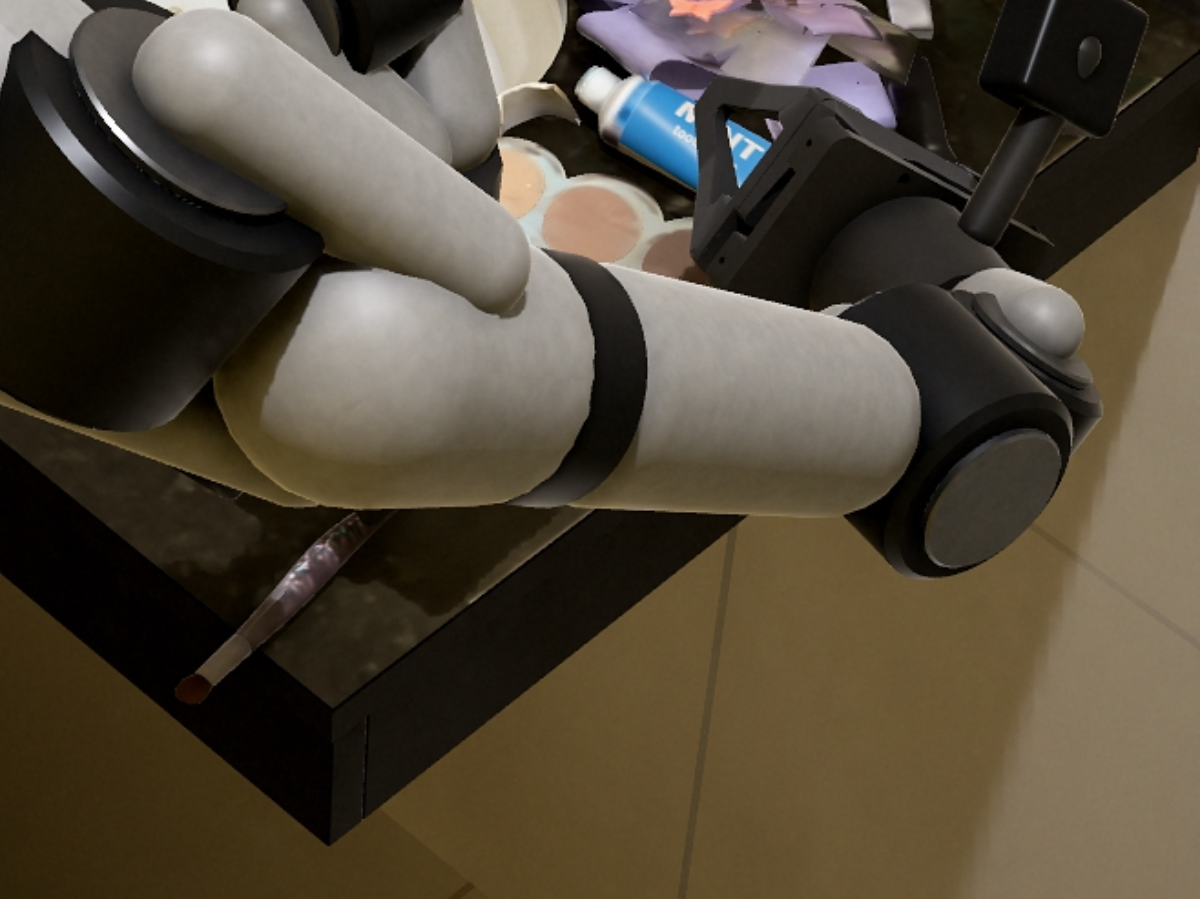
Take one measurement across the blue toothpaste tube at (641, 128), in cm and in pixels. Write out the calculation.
Physical size ≈ 2.8 cm
Endpoints: (627, 154), (665, 84)
Apparent size = √((665 − 627)² + (154 − 84)²) = 80 px
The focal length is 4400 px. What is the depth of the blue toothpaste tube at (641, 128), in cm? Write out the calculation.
Distance from the camera = focal length × physical size ÷ apparent size = 4400 × 2.8 ÷ 80 = 154.0 cm
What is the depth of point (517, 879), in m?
2.39
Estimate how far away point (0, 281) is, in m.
0.98
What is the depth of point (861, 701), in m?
2.05
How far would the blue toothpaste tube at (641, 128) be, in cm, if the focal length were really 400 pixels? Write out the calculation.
Distance from the camera = focal length × physical size ÷ apparent size = 400 × 2.8 ÷ 80 = 14.0 cm
